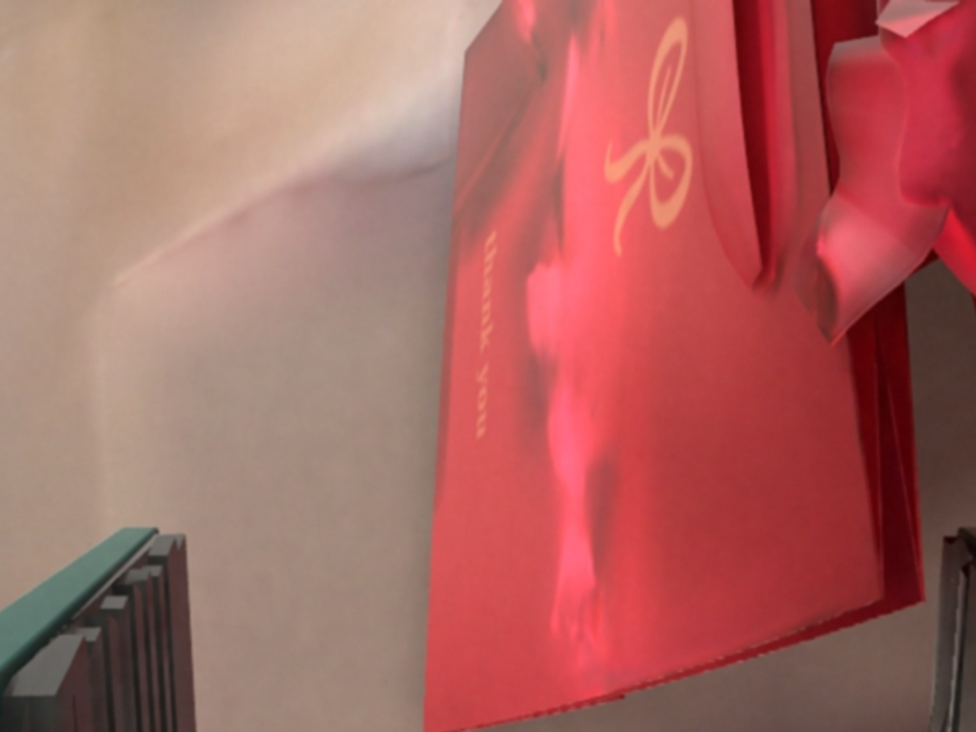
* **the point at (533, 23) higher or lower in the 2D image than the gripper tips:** higher
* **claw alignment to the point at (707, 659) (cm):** right 2, down 0
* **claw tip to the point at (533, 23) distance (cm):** 14
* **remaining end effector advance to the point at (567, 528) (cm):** 5
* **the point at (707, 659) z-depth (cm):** 15
